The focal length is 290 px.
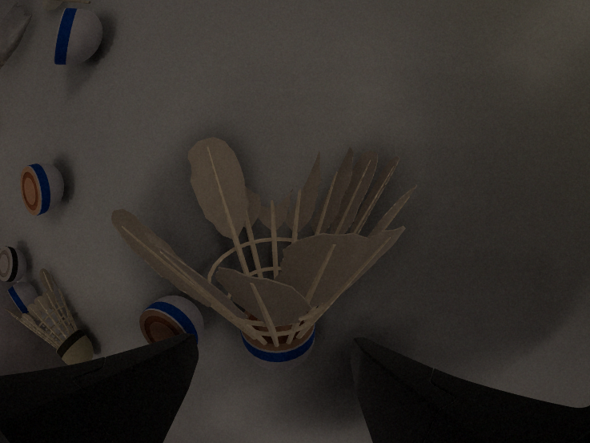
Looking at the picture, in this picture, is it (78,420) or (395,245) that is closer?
(78,420)

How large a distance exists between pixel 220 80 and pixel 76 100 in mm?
87

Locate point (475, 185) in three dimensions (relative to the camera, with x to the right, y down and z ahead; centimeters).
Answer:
(6.0, -1.2, 8.3)

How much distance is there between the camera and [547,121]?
0.228ft

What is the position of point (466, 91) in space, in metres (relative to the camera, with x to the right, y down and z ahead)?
(0.055, -0.042, 0.075)

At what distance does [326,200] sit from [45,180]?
0.134 m

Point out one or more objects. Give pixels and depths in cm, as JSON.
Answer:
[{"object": "blue-banded white dome", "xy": [78, 38], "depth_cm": 7.8}, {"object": "pale stemmed disc", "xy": [57, 0], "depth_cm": 9.1}, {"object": "cream shuttlecock", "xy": [75, 341], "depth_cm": 14.0}, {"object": "black band cork", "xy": [6, 272], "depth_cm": 13.4}]

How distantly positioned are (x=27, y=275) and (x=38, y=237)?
2.15 inches

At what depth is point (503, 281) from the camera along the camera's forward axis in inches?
3.52

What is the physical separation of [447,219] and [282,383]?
10.5 centimetres

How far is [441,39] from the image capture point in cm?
7.2

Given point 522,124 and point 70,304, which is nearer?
point 522,124

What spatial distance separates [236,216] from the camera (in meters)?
0.092

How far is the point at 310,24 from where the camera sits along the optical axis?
0.264ft

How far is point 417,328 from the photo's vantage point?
4.05 inches

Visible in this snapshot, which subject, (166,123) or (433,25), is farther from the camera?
(166,123)

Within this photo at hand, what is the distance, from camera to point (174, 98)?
0.098 m

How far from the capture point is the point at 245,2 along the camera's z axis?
0.268 ft
